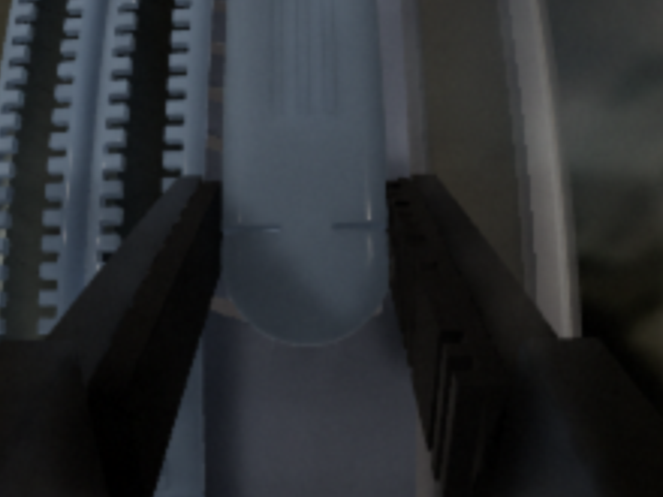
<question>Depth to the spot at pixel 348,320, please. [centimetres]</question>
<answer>8.9</answer>
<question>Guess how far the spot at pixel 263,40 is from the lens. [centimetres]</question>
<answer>9.6</answer>
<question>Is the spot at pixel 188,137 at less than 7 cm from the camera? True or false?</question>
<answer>false</answer>
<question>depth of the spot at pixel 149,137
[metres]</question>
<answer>0.137</answer>
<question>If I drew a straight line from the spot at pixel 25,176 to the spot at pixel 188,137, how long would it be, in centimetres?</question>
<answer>3.8</answer>
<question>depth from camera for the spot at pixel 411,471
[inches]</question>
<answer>5.2</answer>
